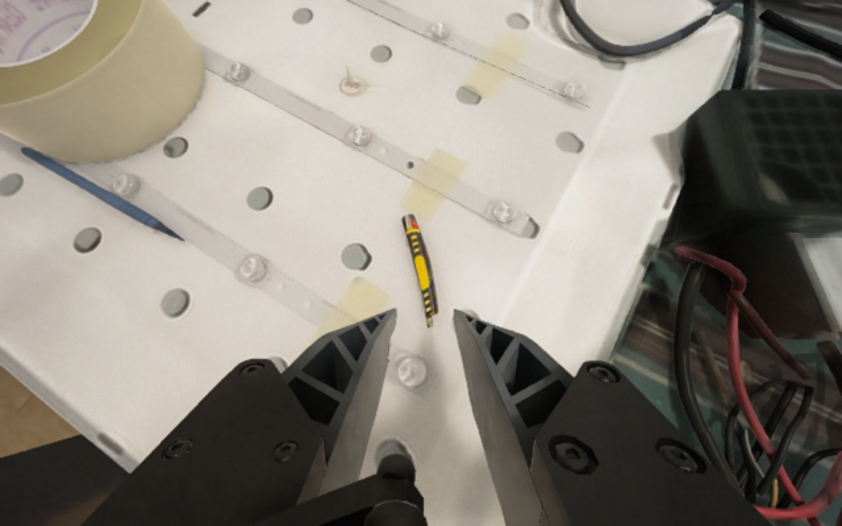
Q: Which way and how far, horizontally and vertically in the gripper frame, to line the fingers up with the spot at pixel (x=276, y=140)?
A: left 4.1 in, up 3.1 in
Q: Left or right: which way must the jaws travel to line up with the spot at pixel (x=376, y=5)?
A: left
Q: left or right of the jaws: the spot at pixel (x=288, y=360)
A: left
